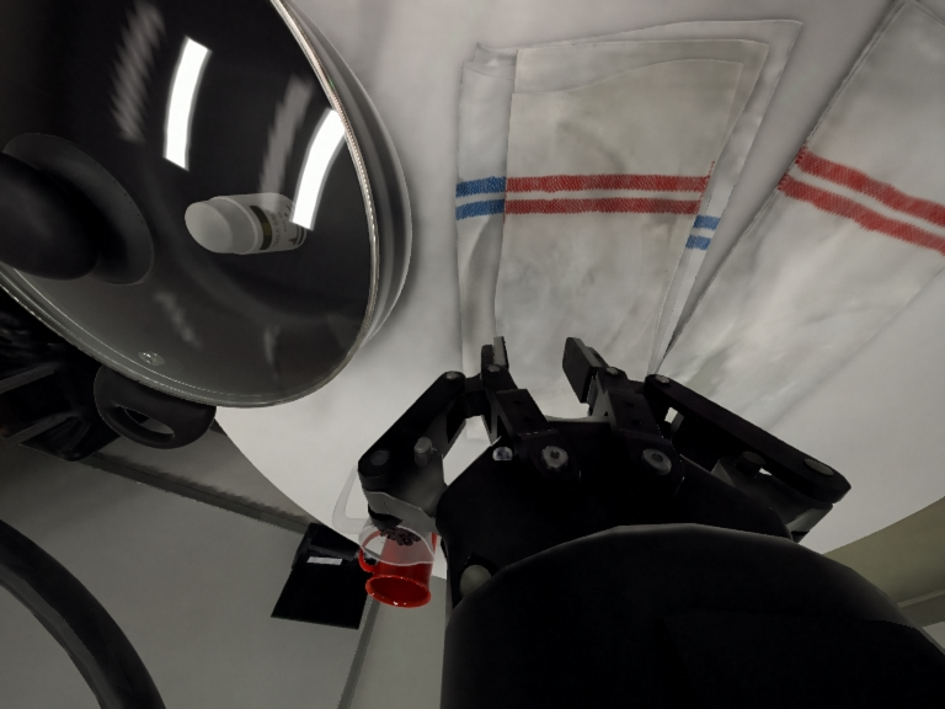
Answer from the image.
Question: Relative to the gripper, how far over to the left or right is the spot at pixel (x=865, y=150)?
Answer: Right 21.8 cm

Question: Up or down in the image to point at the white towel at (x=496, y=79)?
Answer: Up

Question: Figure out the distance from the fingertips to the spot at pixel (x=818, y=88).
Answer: 24.5 cm

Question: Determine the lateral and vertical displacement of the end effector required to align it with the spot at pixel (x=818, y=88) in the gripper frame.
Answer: Right 17.7 cm, up 14.5 cm

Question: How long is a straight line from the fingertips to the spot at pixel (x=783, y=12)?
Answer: 24.3 cm

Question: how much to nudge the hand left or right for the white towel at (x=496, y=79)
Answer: Left 2.4 cm

